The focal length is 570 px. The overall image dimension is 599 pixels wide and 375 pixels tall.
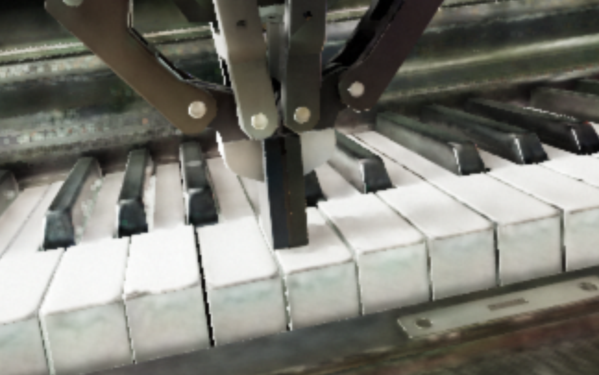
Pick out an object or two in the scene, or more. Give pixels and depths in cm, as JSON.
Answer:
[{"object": "white key", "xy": [154, 255], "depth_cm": 19.5}]

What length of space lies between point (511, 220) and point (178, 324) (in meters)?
0.110

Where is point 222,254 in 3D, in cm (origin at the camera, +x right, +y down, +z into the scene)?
(-2.6, 2.1, 19.6)

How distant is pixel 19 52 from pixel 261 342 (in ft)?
0.643

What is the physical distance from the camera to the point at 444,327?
7.06 inches

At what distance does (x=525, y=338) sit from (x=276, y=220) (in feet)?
0.259

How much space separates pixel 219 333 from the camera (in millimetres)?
183

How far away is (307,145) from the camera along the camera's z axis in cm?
18.4

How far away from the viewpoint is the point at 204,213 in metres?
0.221

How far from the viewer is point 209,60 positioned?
0.995 feet

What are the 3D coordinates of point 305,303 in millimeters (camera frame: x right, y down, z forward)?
(1, 34, 187)

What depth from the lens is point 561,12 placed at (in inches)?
13.52

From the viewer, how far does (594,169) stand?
0.765ft

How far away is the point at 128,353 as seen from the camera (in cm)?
17.8
